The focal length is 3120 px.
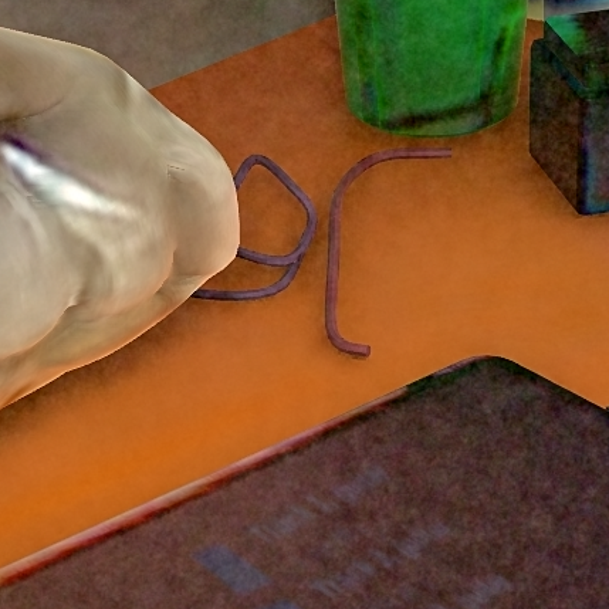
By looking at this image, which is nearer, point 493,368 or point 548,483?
point 548,483

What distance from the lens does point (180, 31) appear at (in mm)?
941

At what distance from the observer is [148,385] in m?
0.781

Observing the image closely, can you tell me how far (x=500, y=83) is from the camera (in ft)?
2.953

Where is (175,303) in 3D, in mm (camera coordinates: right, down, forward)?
(-31, 0, 751)

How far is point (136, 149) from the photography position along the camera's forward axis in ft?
2.399

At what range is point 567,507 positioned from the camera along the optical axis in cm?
71.0

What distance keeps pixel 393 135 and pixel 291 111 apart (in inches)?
1.37

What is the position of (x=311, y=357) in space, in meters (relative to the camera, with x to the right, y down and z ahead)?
(0.002, 0.013, 0.792)

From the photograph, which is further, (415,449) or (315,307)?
(315,307)

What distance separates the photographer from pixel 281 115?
3.019 ft

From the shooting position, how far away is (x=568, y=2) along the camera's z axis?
970 millimetres

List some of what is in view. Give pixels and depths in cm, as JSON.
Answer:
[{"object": "green cup", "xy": [453, 68], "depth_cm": 88.9}, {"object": "tangled purple-grey cable", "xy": [297, 260], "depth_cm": 83.2}, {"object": "reddish-purple cable", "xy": [335, 225], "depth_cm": 84.3}]

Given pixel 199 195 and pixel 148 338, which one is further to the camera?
pixel 148 338

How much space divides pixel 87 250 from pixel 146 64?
23.6 cm

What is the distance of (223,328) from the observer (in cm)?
80.6

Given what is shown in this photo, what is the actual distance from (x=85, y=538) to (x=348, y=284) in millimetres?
149

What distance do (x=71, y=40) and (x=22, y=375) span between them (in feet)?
0.695
